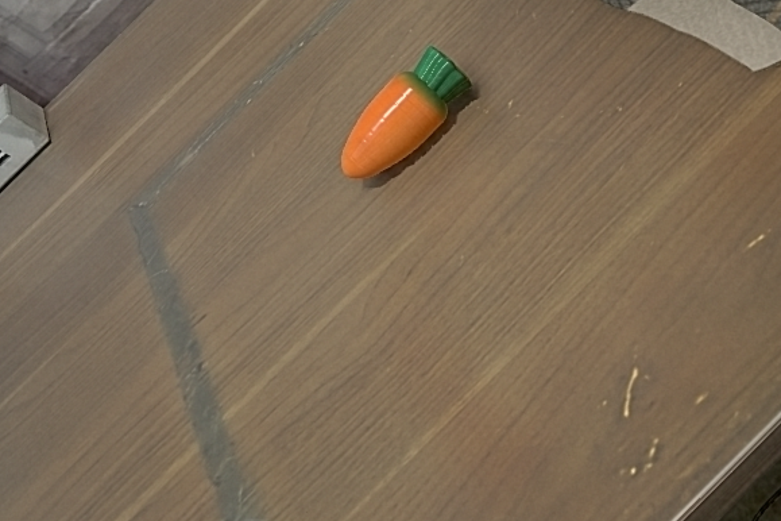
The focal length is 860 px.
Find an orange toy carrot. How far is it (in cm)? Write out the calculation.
Pixel: (398, 126)
Edges: (344, 173), (454, 63)
Apparent size = √((454 − 344)² + (173 − 63)²) = 156 px
Real size ≈ 9.1 cm
Distance from the camera = focal length × real size / apparent size = 860 × 9.1 / 156 = 50.2 cm
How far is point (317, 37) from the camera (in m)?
0.655
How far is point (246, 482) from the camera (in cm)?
44.6
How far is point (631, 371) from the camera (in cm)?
36.6
